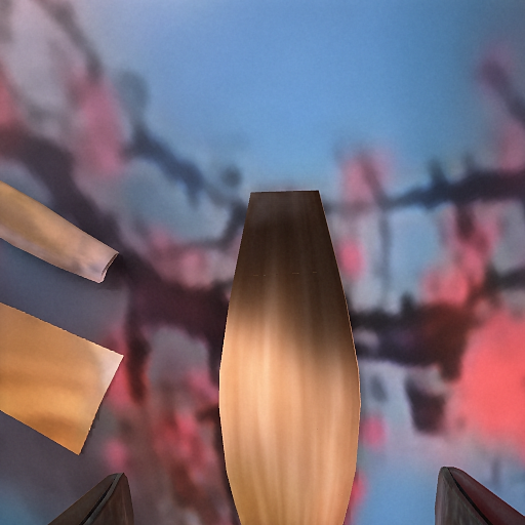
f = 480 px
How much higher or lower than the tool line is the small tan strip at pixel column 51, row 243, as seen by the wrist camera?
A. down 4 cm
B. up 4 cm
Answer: B
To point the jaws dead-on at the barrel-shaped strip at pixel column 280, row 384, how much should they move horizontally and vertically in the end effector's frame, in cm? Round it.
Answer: Right 0 cm; up 1 cm
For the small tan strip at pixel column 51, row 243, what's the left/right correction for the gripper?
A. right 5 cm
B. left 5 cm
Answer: B
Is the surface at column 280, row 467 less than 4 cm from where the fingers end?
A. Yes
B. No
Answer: A
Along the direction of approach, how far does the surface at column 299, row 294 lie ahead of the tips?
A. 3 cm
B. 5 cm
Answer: A
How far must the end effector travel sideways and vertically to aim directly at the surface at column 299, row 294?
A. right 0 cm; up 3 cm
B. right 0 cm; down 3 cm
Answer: A
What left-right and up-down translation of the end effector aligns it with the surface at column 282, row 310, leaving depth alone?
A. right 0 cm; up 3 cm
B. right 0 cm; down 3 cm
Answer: A
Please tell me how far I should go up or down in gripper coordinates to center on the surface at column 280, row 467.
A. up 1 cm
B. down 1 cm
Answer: B
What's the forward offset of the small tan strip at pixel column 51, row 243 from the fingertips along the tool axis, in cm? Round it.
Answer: 3 cm
